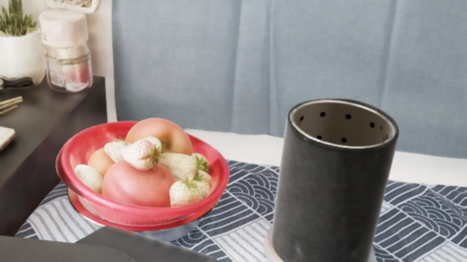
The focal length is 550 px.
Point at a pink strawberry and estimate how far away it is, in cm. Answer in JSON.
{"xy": [138, 157], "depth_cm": 55.6}
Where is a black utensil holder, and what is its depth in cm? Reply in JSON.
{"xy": [354, 175], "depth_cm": 49.9}
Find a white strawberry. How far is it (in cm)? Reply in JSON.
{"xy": [176, 163], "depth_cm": 59.5}
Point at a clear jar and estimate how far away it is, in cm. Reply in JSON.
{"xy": [75, 54], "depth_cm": 75.2}
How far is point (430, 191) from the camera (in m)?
0.726
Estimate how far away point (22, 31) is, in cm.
73.8
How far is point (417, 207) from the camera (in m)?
0.697
